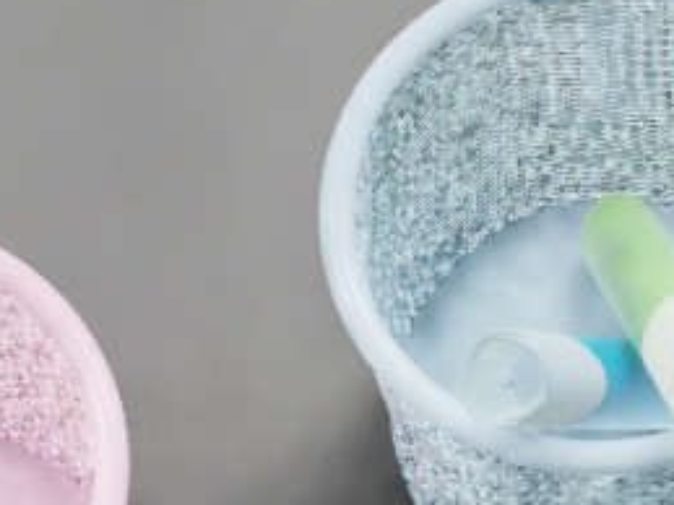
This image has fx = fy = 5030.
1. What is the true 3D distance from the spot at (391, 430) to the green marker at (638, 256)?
0.077 meters
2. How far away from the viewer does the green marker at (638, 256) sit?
0.855 meters
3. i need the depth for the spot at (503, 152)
0.891 meters
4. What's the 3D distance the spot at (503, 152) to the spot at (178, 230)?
0.070 meters
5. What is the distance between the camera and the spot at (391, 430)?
0.911 meters
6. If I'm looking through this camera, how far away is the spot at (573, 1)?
0.844 meters
